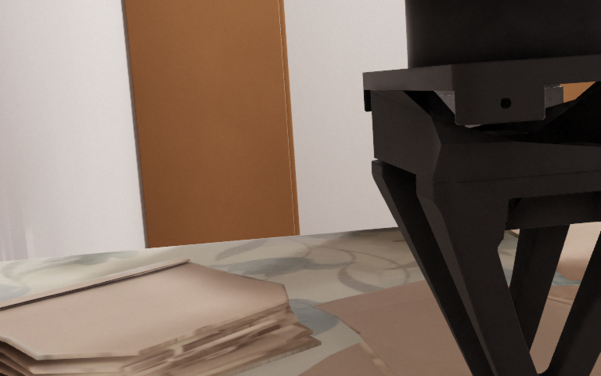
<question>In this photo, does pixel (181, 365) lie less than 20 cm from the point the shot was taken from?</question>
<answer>no</answer>
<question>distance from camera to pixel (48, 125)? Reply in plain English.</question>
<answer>About 115.6 cm from the camera.</answer>
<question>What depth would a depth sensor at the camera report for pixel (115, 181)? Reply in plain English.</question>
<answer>I'd estimate 181.3 cm.</answer>
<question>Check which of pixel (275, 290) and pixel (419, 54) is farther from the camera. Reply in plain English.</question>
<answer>Pixel (275, 290) is further away.</answer>
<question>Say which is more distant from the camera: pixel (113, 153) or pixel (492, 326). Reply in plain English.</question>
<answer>Pixel (113, 153) is the farther one.</answer>
